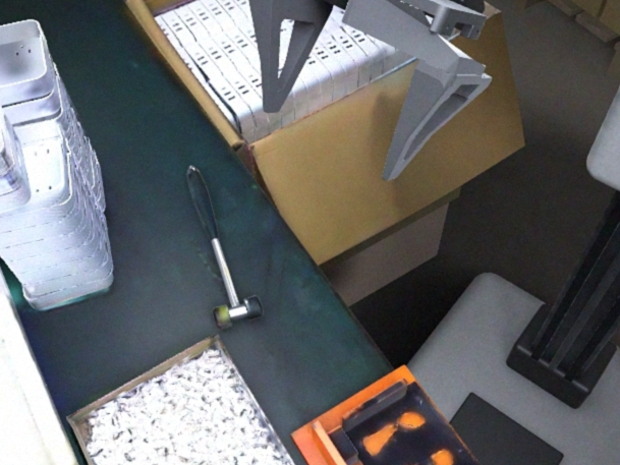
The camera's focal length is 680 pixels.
what depth is pixel (524, 113) at
~6.8ft
what depth is pixel (454, 118) at
~3.8ft
what depth is pixel (295, 278) at
~2.8ft
what depth is pixel (64, 120) at
~2.5ft
what depth is pixel (436, 352) at
~4.5ft
what depth is pixel (619, 381) at
~4.4ft
How far is pixel (64, 120) located from pixel (436, 352)?
~3.0ft
I want to know how far pixel (438, 291) is from the camera.
~5.6ft
